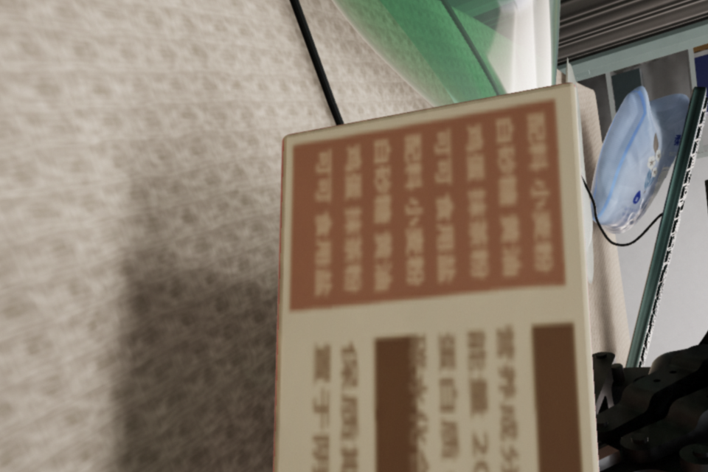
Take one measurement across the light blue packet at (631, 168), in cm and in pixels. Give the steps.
Actual size ≈ 18.2 cm
Endpoints: (606, 231), (660, 98)
Size in the image = √((660 − 606)² + (231 − 98)²) = 144 px
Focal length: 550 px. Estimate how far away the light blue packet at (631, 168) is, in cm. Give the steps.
Distance = focal length × actual size / size in the image = 550 × 18.2 / 144 = 69.5 cm
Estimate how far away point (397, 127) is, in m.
0.097
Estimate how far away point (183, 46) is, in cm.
14.7
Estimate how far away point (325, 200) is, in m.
0.097
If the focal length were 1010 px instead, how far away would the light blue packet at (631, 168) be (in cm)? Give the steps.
Distance = focal length × actual size / size in the image = 1010 × 18.2 / 144 = 127.7 cm
